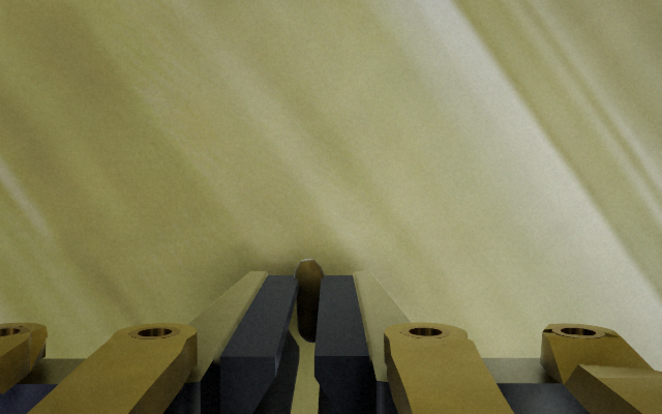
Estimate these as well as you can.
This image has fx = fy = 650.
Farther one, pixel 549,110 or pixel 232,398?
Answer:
pixel 549,110
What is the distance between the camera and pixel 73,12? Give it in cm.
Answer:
17.1 centimetres
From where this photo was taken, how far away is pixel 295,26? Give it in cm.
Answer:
17.1 centimetres
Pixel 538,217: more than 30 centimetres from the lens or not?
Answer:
nope
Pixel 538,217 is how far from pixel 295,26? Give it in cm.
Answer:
8.2 centimetres
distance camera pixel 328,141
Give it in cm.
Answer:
17.3 centimetres
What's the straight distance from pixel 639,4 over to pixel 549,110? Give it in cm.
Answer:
3.6 centimetres
